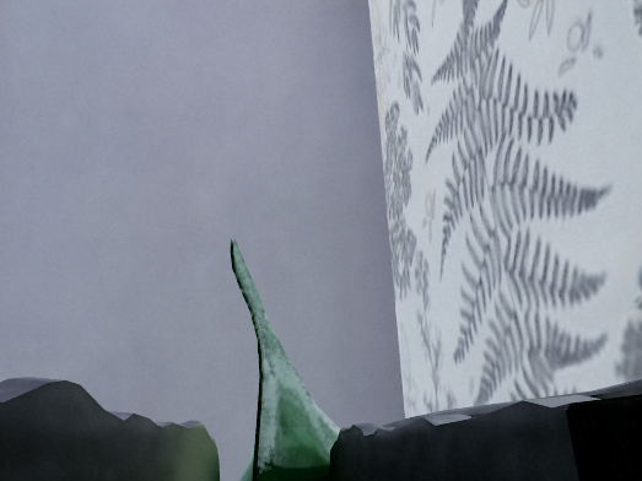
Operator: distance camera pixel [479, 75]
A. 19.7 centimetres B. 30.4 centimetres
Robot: A. 19.7 centimetres
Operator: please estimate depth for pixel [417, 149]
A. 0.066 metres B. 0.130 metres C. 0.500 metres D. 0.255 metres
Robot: D. 0.255 metres
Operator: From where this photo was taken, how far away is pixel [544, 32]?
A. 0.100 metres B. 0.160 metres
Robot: B. 0.160 metres
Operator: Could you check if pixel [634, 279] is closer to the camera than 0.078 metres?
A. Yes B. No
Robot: B. No
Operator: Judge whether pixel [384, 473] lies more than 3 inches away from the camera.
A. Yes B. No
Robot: B. No
